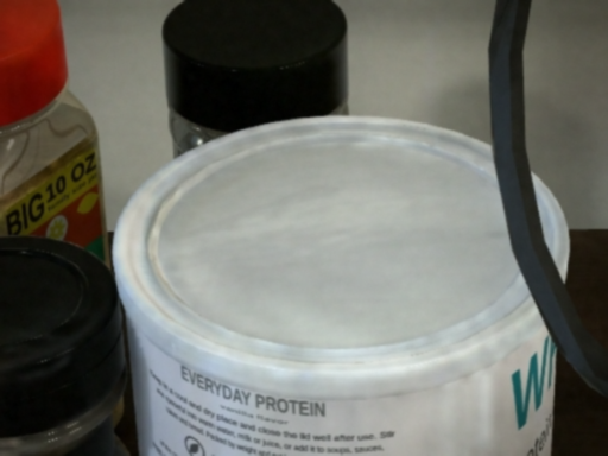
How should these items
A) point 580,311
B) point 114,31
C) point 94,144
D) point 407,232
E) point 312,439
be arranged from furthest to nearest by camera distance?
point 114,31, point 580,311, point 94,144, point 407,232, point 312,439

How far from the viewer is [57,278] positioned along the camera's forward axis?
0.467 metres

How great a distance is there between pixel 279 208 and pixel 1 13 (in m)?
0.115

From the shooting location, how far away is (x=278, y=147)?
495 millimetres

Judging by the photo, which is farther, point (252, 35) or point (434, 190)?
point (252, 35)

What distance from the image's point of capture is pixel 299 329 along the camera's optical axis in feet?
1.423

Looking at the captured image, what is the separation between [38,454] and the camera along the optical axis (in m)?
0.459

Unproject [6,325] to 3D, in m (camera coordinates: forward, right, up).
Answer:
(0.452, -0.066, -0.022)

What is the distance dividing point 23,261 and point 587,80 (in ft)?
1.243

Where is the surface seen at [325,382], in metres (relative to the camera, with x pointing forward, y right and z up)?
(0.420, 0.005, -0.032)

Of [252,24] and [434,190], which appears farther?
[252,24]

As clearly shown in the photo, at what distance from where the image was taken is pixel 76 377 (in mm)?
449

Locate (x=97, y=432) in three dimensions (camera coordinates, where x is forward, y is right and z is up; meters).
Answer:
(0.470, -0.048, -0.048)

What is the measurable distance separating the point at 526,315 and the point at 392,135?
8.0 centimetres

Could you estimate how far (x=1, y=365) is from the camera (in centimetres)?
44.0

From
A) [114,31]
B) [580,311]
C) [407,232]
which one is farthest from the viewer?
[114,31]

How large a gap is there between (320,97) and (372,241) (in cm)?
13.3

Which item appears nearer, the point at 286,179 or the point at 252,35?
the point at 286,179

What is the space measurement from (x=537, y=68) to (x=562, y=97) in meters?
0.017

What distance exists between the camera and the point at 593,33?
31.09 inches

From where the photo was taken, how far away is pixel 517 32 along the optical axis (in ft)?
1.044

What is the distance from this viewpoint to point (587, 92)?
80.3 centimetres

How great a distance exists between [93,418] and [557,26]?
1.250 ft
